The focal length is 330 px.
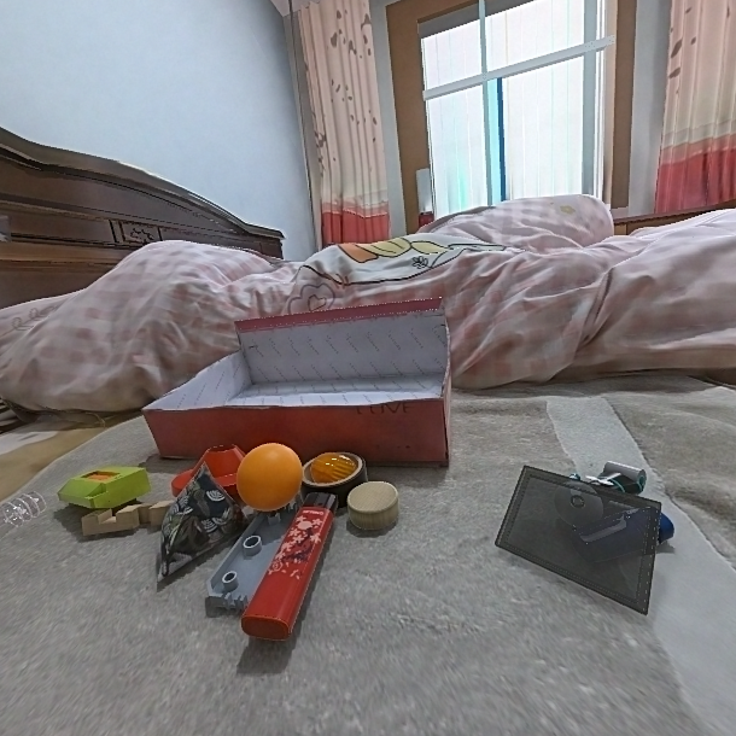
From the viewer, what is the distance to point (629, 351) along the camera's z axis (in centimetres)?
35.1

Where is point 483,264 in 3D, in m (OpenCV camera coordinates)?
(0.145, -0.131, 0.414)

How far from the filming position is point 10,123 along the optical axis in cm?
101.8

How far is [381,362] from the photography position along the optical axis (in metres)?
0.415

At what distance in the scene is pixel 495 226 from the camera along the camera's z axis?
2.218 ft

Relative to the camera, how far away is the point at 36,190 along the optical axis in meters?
0.986

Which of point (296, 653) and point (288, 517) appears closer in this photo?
point (296, 653)

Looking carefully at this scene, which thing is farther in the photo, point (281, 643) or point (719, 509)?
point (719, 509)

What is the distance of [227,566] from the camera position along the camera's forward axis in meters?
0.181

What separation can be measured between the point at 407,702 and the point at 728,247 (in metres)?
0.521

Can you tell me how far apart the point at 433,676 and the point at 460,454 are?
16.0 cm

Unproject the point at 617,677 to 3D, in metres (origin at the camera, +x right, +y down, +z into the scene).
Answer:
(0.085, 0.105, 0.114)

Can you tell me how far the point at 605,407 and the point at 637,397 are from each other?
0.152 feet

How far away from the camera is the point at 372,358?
1.368ft

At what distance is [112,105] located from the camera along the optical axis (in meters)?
1.316

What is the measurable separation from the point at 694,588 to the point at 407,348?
0.297m

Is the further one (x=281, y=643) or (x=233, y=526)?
(x=233, y=526)

